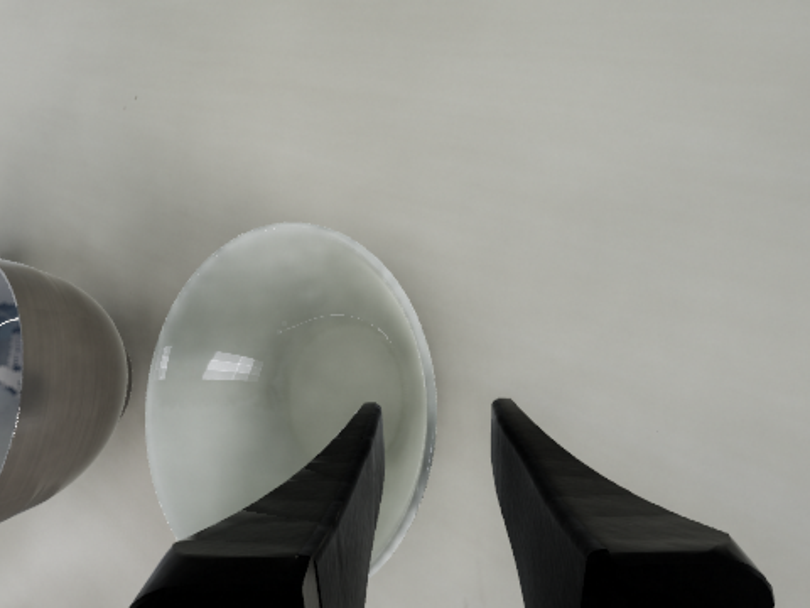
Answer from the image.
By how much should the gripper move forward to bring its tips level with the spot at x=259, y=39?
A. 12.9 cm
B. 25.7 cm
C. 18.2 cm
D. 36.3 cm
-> C
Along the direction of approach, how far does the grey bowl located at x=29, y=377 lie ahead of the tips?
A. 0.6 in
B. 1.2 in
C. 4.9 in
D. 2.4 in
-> D
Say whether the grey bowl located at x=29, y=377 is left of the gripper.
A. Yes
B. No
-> A
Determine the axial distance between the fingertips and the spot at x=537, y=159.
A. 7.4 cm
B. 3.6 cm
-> A
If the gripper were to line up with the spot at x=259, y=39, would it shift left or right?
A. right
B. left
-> B
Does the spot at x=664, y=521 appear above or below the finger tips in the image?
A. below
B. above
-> A
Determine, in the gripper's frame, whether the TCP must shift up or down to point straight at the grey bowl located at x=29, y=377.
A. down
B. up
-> A
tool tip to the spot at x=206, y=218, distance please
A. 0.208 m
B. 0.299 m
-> A
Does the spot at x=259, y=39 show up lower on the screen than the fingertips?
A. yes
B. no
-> B
